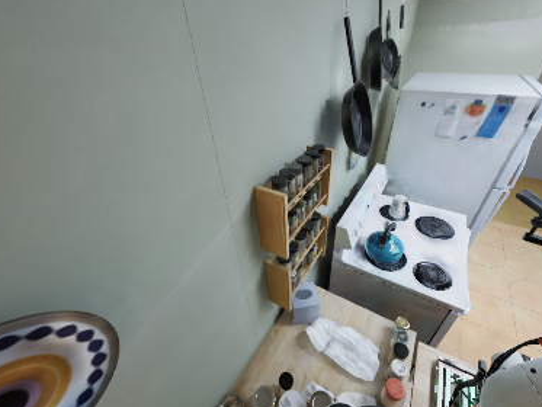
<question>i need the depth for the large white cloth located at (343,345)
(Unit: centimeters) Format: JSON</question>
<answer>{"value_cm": 92.0}</answer>
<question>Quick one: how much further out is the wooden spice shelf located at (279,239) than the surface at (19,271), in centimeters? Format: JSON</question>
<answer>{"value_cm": 39.2}</answer>
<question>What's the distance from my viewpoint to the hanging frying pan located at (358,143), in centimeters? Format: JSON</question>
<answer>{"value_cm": 97.7}</answer>
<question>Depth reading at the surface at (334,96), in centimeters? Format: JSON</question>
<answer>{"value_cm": 92.3}</answer>
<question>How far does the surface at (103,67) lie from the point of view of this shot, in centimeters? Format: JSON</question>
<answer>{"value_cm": 30.7}</answer>
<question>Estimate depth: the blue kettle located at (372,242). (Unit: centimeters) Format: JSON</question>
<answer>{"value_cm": 125.4}</answer>
